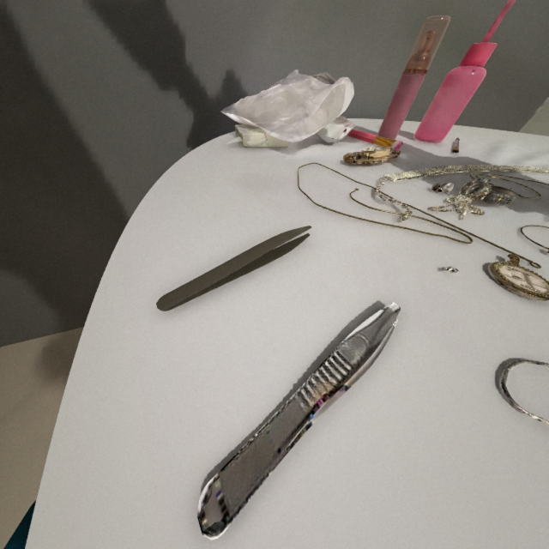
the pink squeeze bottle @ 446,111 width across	2.1 inches.
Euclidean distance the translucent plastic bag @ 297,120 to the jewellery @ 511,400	11.6 inches.
